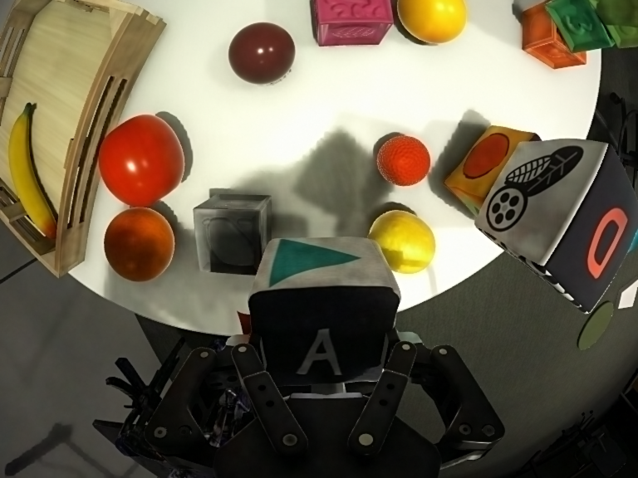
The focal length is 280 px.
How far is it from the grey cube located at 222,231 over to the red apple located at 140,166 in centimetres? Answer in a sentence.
They're about 8 cm apart.

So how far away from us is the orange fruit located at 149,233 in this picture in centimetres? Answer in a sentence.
Its depth is about 20 cm.

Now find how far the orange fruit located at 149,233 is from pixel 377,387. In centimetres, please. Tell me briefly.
~21 cm

